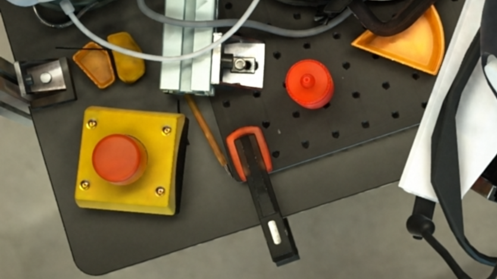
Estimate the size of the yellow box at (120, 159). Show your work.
Real size ~ 8.7 cm
Edge pixels: (79, 156), (184, 165)
Size in the image = sqrt((184 - 79)**2 + (165 - 156)**2) = 105 px
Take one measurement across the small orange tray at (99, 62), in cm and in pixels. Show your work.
Real size ~ 2.4 cm
Edge pixels: (87, 74), (108, 54)
Size in the image = sqrt((108 - 87)**2 + (74 - 54)**2) = 29 px
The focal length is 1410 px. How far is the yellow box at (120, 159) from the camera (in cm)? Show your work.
Distance from the camera = focal length * real size / size in the image = 1410 * 8.7 / 105 = 116.8 cm
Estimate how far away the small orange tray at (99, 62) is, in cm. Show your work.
Distance from the camera = focal length * real size / size in the image = 1410 * 2.4 / 29 = 116.7 cm
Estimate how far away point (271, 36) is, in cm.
114.6
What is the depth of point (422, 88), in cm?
114.4
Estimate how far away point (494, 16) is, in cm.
71.1
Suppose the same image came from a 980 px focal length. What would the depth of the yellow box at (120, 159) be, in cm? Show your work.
Distance from the camera = focal length * real size / size in the image = 980 * 8.7 / 105 = 81.2 cm
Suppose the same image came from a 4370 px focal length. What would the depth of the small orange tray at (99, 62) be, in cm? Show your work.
Distance from the camera = focal length * real size / size in the image = 4370 * 2.4 / 29 = 361.7 cm
